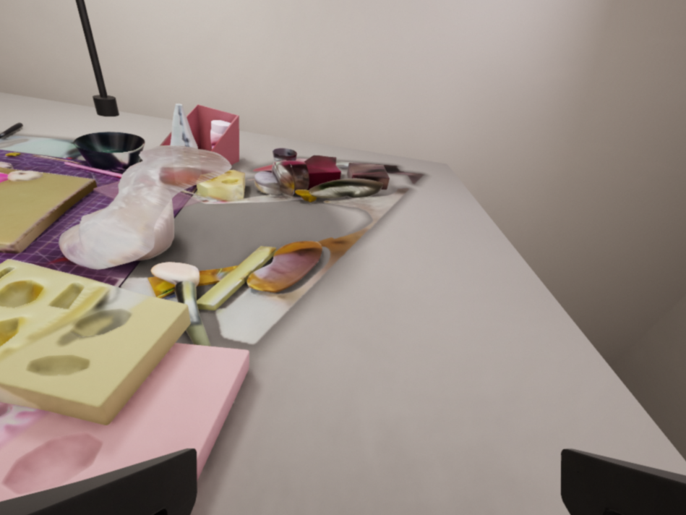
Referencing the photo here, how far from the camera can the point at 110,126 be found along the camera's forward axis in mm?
583

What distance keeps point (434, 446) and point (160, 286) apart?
24.7 cm

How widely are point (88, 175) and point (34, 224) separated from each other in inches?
5.66

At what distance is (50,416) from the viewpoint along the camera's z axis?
168 millimetres

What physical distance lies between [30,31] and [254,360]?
804 mm

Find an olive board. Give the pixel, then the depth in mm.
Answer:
(1, 221), 303 mm

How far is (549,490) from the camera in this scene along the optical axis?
0.641 ft

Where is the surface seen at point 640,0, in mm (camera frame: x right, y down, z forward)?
(544, -469, 591)

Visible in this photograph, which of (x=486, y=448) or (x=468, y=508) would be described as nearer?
(x=468, y=508)

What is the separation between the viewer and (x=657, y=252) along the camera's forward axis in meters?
0.91

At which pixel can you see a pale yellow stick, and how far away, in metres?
(218, 291), 0.280 metres

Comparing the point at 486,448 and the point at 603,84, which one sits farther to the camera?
the point at 603,84

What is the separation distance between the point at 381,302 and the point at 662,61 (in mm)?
815

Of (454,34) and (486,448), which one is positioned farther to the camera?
(454,34)

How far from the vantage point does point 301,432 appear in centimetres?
20.1

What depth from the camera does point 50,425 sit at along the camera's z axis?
0.541 feet

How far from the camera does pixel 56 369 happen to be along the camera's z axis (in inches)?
6.89

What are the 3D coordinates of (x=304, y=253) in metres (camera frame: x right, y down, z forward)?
(-0.040, -0.004, 0.343)

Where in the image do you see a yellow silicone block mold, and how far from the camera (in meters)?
(70, 331), 0.189 meters

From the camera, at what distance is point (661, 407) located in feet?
3.39
